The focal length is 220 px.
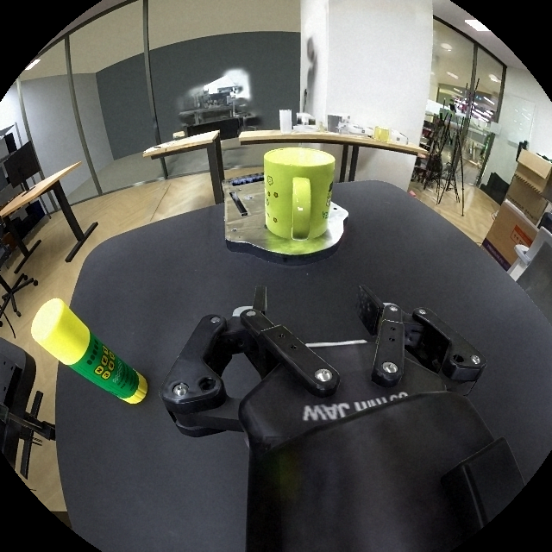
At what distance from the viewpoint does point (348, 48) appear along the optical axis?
1.01m

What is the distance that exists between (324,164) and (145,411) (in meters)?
0.29

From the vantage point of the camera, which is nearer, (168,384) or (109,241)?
(168,384)

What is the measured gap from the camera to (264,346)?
0.308 ft

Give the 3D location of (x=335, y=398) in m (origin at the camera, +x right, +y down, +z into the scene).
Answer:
(0.020, 0.041, 0.067)

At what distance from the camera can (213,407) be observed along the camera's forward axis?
68 mm

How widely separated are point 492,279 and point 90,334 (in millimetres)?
494

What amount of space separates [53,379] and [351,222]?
5.263 feet

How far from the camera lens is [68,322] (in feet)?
0.28

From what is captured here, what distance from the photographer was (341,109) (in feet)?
4.62

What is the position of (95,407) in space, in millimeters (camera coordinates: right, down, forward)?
(-172, 125, 138)

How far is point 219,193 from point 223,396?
4.982 ft

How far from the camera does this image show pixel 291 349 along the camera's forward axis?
83 mm

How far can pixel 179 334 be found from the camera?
203 millimetres

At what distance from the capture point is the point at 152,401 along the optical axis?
153 millimetres

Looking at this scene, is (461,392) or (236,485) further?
(236,485)

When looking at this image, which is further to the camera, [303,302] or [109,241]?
[109,241]
